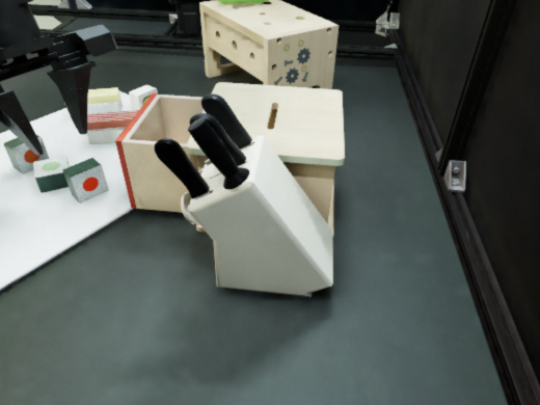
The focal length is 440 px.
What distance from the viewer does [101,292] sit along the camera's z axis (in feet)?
1.372

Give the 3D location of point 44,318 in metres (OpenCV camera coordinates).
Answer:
(-0.201, 0.103, 0.395)

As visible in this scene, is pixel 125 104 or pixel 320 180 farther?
pixel 125 104

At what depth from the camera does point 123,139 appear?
0.447 metres

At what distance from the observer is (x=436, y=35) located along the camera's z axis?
68.7 cm

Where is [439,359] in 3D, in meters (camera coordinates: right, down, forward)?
(0.143, 0.133, 0.367)

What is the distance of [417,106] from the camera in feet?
2.268

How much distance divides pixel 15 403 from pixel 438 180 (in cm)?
49.0

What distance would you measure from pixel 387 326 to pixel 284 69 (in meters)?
0.406

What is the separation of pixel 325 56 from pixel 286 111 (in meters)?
0.246

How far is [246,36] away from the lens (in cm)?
65.4

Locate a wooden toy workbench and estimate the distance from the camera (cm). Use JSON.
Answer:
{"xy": [258, 35], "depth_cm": 61.9}

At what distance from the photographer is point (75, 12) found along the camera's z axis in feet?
3.496

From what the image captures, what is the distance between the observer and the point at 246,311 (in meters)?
0.403

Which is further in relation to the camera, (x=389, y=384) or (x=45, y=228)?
(x=45, y=228)

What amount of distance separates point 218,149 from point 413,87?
21.38 inches

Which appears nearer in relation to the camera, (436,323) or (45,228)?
(436,323)

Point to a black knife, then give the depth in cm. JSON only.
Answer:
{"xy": [189, 176], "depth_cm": 34.9}

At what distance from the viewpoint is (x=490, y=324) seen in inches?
14.83
